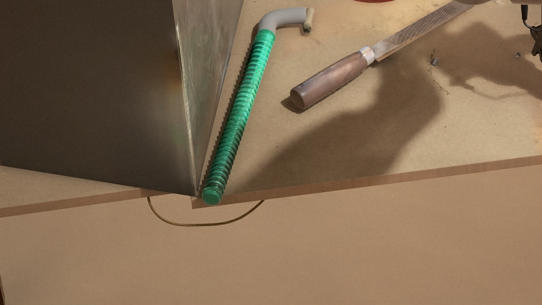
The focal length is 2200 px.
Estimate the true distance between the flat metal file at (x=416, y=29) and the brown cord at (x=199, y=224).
41 centimetres
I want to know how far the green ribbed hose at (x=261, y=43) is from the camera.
282 centimetres
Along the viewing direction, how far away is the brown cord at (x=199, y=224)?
267 centimetres
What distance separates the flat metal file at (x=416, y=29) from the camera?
284 centimetres
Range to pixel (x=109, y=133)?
263 centimetres
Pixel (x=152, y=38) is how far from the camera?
251 centimetres
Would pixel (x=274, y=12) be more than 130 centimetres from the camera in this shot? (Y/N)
Y
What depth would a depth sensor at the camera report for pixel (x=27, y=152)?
269 centimetres
